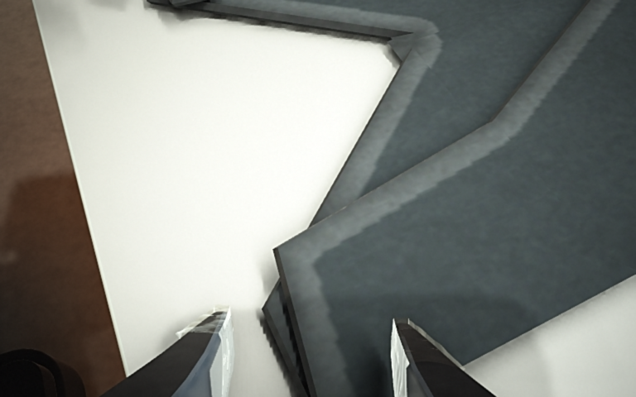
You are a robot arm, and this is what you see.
Query: What lateral and vertical jog brings the TCP onto the line toward the surface at 283,145? Answer in cm. Count right and up as positive.
Result: (-0.8, 2.2)
Query: to reach the surface at 312,145 the gripper should move how much each direction in its frame
Answer in cm. Count right and up and forward as positive.
Result: (0.0, 2.2, 5.5)
Query: Which side of the fingers is the surface at 377,331 on, and how far over? Answer in cm. Count right as positive.
Result: 1.4
Query: How far is the surface at 283,145 in front of your fingers, counting only the direction they point? Answer in cm.
Result: 5.5
Query: How far forward must the end effector still travel before its fingertips come level with the surface at 377,331? Answer in cm.
Result: 0.7
